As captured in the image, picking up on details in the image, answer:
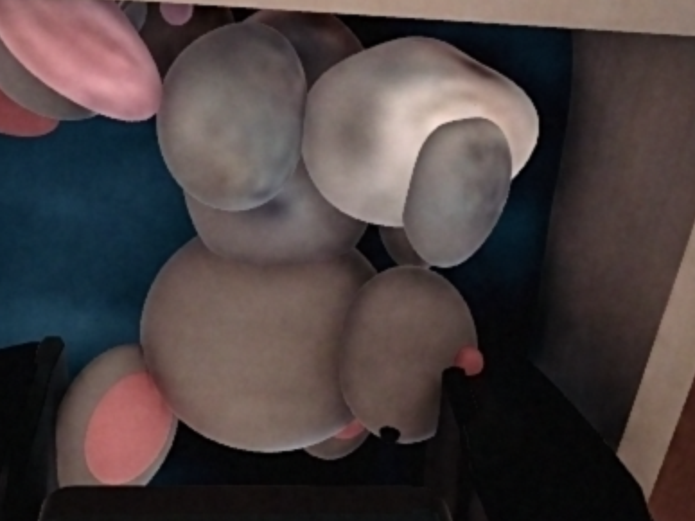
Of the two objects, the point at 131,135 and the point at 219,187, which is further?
the point at 131,135

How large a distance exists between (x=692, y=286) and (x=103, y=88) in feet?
0.212

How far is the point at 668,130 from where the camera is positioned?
0.125m

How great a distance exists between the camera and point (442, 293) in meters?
0.136

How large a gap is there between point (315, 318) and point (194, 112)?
0.030 meters

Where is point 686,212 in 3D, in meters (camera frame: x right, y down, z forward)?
(0.034, -0.005, 0.119)

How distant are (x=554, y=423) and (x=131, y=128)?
68 millimetres

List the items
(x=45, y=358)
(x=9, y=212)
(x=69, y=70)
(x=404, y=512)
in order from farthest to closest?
(x=9, y=212) → (x=45, y=358) → (x=69, y=70) → (x=404, y=512)

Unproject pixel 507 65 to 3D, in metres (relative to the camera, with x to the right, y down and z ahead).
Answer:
(0.022, -0.026, 0.156)

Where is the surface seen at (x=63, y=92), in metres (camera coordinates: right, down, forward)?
(-0.029, -0.017, 0.114)

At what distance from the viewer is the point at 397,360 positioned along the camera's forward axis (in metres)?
0.131

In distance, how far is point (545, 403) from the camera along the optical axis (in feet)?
0.418

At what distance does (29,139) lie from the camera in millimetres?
151

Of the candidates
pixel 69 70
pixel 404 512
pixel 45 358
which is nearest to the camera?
pixel 404 512

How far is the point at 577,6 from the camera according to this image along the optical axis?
0.103 metres

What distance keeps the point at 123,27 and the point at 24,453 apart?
4.5 cm

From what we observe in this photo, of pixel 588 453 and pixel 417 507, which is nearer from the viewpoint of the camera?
pixel 417 507

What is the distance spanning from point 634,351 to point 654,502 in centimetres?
15.2

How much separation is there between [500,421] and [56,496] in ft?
0.195

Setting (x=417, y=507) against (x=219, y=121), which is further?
(x=219, y=121)

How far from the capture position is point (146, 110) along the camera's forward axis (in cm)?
12.2

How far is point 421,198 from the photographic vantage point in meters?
0.123

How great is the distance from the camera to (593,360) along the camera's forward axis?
0.479 feet
